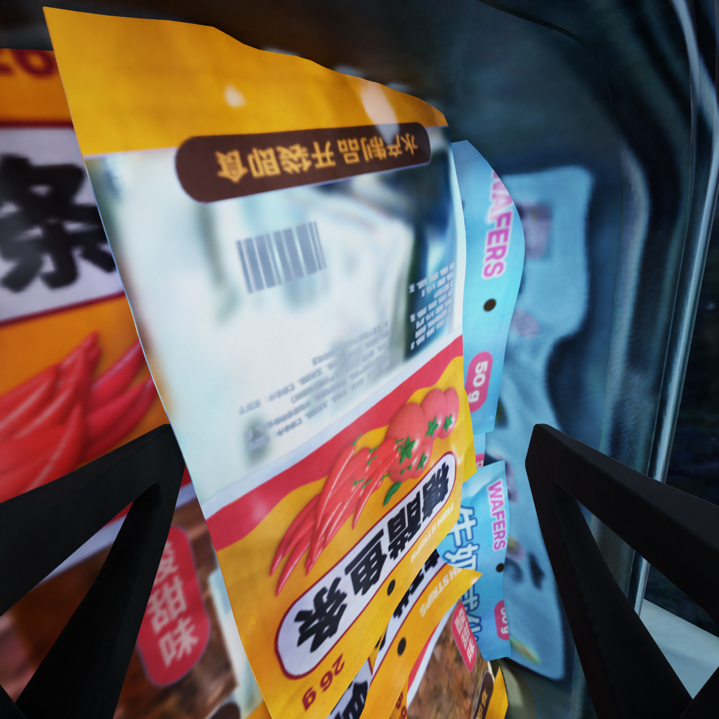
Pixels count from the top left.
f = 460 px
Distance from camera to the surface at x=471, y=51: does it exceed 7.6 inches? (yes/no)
no
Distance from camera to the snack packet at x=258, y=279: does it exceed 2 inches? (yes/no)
yes
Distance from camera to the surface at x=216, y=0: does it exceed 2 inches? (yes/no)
yes
